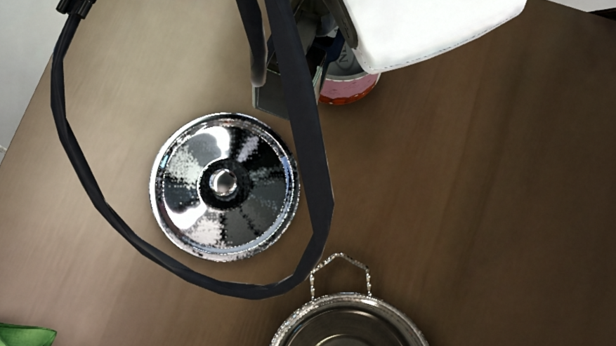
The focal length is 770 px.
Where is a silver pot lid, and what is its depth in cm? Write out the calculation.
Location: (201, 182)
Opposite edges: (170, 241), (278, 133)
Size in the image = sqrt((278 - 170)**2 + (241 - 133)**2) = 153 px
Physical size ~ 9.8 cm
Distance = focal length * physical size / size in the image = 770 * 9.8 / 153 = 49.3 cm
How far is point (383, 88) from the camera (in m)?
0.520
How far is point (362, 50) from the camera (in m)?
0.274
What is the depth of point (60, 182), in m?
0.508
